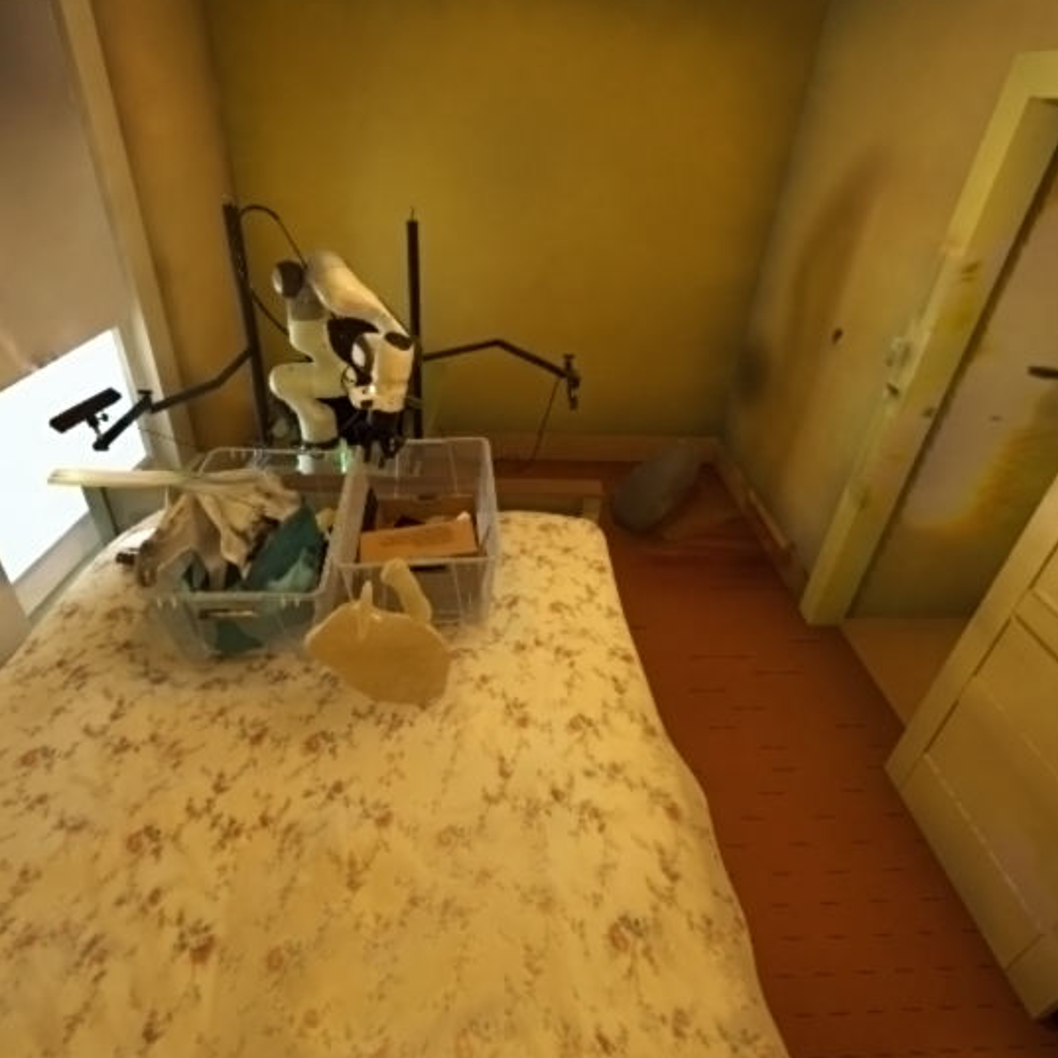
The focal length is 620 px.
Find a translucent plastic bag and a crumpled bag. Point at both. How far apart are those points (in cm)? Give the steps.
Translucent plastic bag: at (359, 637), depth ≈ 123.0 cm
Crumpled bag: at (231, 529), depth ≈ 135.0 cm
Difference in the image plane ≈ 36.9 cm
Depth difference = 135.0 - 123.0 = 12.0 cm
Straight-line distance = √(difference in the image plane² + depth difference²) = √(36.9² + 12.0²) = 38.8 cm
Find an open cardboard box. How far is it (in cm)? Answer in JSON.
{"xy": [456, 534], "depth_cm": 149.2}
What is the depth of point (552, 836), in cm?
116.0
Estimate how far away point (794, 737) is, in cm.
222.9
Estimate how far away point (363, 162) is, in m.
2.898
